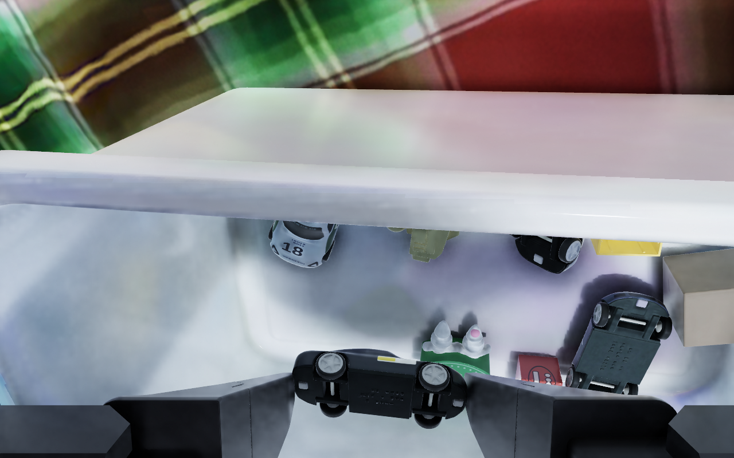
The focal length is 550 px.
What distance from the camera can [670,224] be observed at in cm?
8.8

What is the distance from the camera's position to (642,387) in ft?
0.850

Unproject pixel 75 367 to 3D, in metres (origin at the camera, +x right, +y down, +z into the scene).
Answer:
(-0.084, 0.040, 0.159)

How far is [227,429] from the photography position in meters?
0.130

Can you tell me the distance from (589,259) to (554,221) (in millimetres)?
154

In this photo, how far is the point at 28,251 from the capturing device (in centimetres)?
14.0

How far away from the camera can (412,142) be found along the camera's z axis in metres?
0.142

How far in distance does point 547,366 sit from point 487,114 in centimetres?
13.5

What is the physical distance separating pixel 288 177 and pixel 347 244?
0.148 meters

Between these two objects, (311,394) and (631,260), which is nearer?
(311,394)

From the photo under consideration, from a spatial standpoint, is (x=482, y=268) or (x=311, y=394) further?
(x=482, y=268)

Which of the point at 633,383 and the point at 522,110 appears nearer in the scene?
the point at 522,110

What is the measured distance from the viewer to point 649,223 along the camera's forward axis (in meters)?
0.088

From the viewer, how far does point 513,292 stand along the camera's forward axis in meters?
0.244

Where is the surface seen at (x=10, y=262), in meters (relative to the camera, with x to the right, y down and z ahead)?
(-0.086, 0.008, 0.134)

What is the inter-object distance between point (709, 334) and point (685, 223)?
5.84 inches

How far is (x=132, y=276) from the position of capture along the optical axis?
18.3 cm
